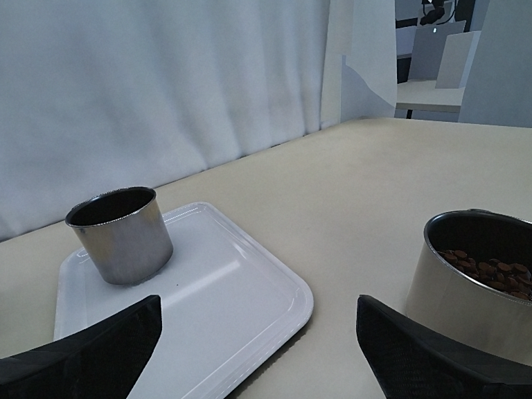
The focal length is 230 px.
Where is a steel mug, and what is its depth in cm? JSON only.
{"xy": [133, 222], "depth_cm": 21.8}
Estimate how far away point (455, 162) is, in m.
0.425
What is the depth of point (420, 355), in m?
0.068
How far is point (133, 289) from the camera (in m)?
0.237
